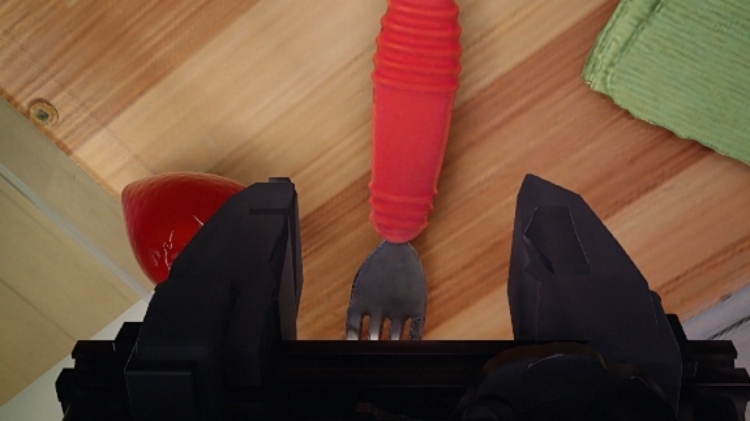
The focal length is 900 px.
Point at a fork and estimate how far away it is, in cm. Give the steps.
Position in the image: (421, 63)
Edges: (371, 150), (443, 158)
Span in pixels = √((443 - 371)² + (158 - 150)²) = 72 px
True span ≈ 2.0 cm
Distance = focal length · true span / span in pixels = 900 · 2.0 / 72 = 25.0 cm
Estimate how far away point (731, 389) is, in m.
0.124
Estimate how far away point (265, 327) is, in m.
0.127
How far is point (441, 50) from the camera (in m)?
0.238
